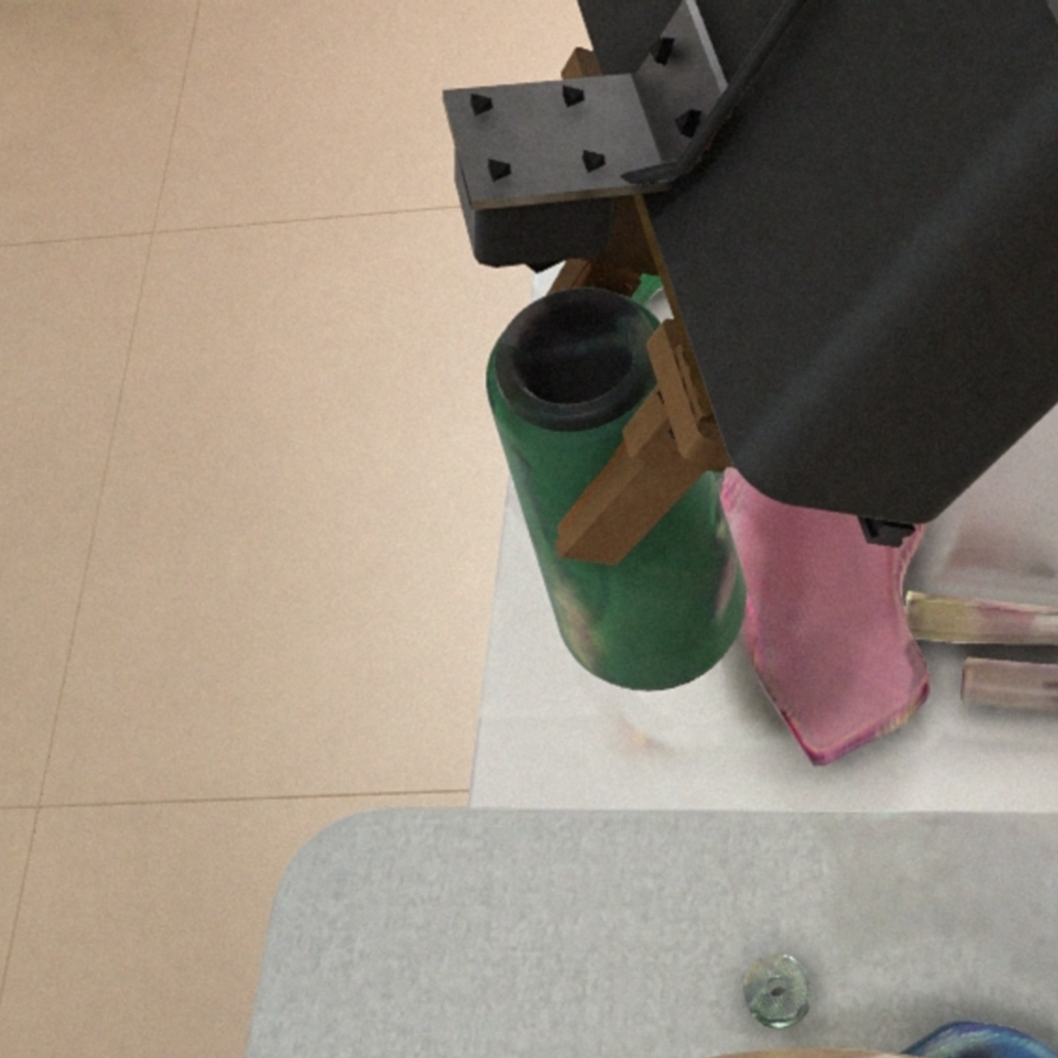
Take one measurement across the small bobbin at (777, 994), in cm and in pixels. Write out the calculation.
Actual span ≈ 2.2 cm
Opposite edges: (777, 955), (777, 1027)
Apparent span = 1027 − 955 = 72 px
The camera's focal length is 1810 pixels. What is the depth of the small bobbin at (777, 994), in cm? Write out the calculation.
Depth = focal length × actual span / apparent span = 1810 × 2.2 / 72 = 55.3 cm
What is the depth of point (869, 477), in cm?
28.7
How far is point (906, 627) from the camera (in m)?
0.644
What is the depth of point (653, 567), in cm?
38.7
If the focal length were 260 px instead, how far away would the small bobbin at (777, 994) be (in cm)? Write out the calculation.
Depth = focal length × actual span / apparent span = 260 × 2.2 / 72 = 7.9 cm
